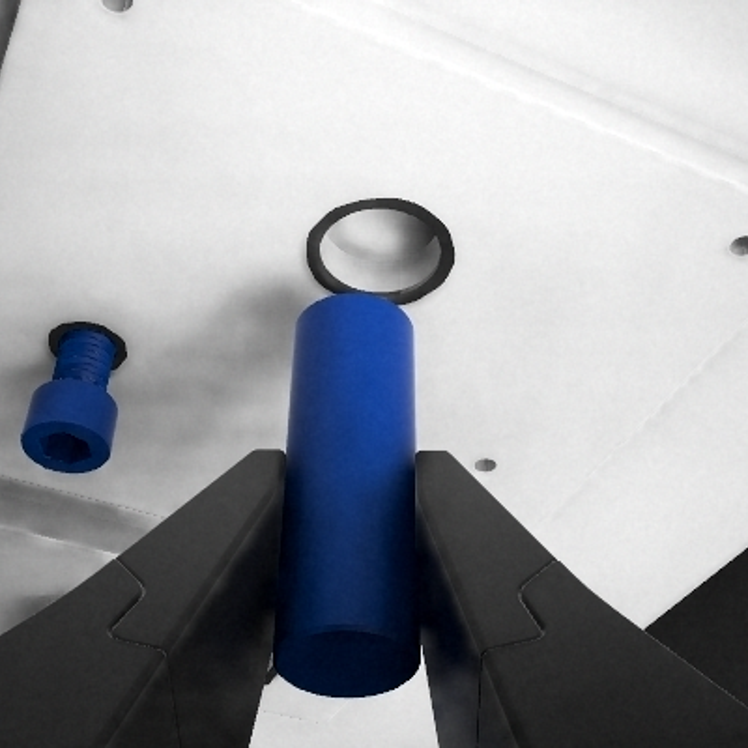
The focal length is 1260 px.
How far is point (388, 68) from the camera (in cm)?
15.4
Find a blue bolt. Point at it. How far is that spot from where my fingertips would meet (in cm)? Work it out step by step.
Where the fingertips would meet: at (364, 471), depth: about 15.5 cm
Blue bolt: at (64, 423), depth: about 17.6 cm
Ahead = object depth - fingertip depth = 17.6 - 15.5 = 2.1 cm
Right of the fingertips: about -4.3 cm
Down from the fingertips: about -0.5 cm
Straight-line distance = sqrt(ahead^2 + right^2 + down^2) = sqrt(2.1^2 + (-4.3)^2 + (-0.5)^2) = 4.8 cm
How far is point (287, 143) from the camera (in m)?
0.163
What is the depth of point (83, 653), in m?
0.100
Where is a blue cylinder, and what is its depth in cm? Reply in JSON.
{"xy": [363, 606], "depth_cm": 13.3}
